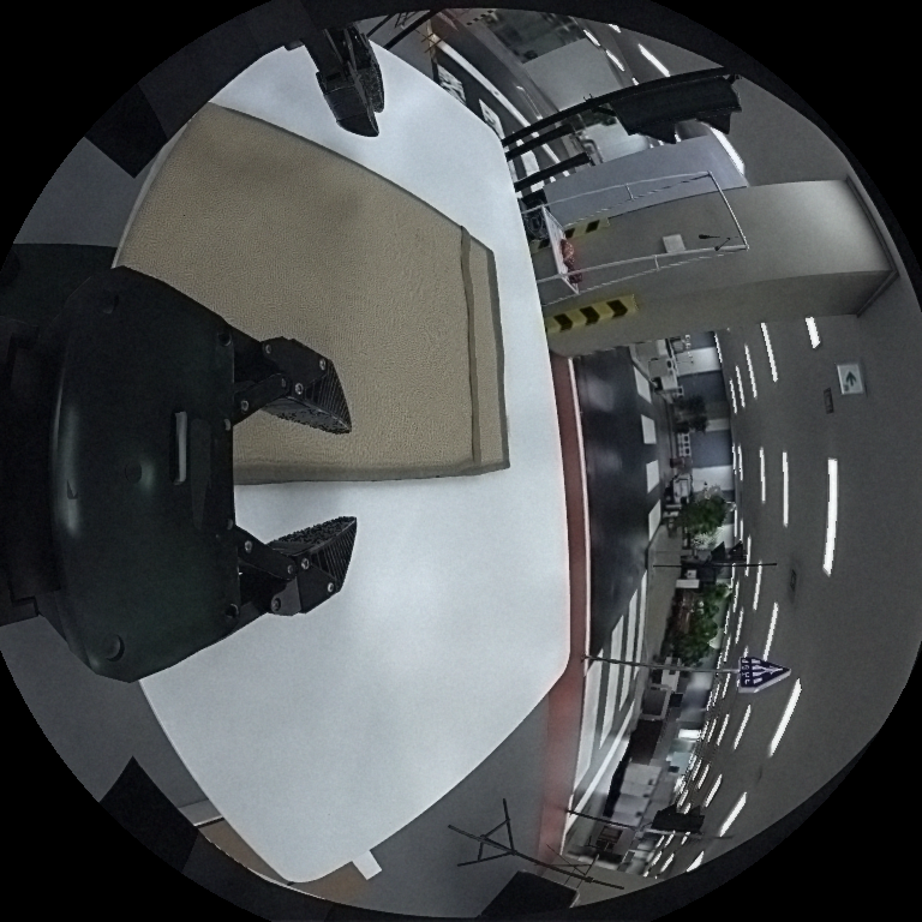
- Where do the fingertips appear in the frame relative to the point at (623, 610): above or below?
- Above
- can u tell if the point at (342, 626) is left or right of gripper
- Left
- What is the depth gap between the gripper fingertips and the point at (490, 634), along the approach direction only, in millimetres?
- 195 millimetres
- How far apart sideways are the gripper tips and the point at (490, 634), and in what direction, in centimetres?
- 8.1 centimetres to the right
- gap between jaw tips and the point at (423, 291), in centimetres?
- 22.3 centimetres
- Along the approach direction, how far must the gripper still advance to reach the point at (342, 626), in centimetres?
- 3.5 centimetres
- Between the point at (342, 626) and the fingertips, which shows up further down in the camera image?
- The point at (342, 626)
